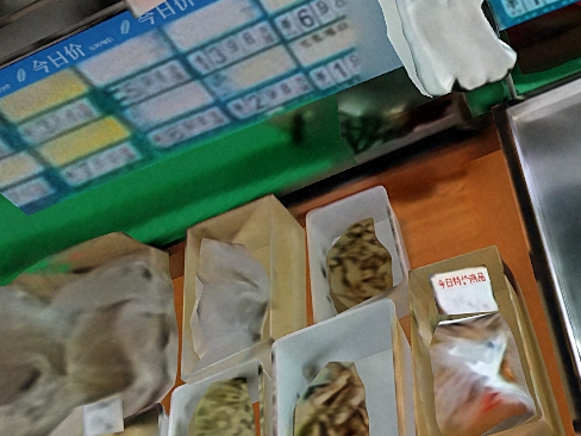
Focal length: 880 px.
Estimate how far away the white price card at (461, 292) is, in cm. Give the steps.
Actual span ≈ 10.5 cm
Opposite edges: (433, 297), (491, 287)
Span in pixels = sqrt((491 - 433)^2 + (297 - 287)^2) = 59 px
Depth = focal length * actual span / span in pixels = 880 * 10.5 / 59 = 156.6 cm
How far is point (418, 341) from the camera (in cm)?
160.8
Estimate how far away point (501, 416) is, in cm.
140.4
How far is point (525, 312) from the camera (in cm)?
162.4
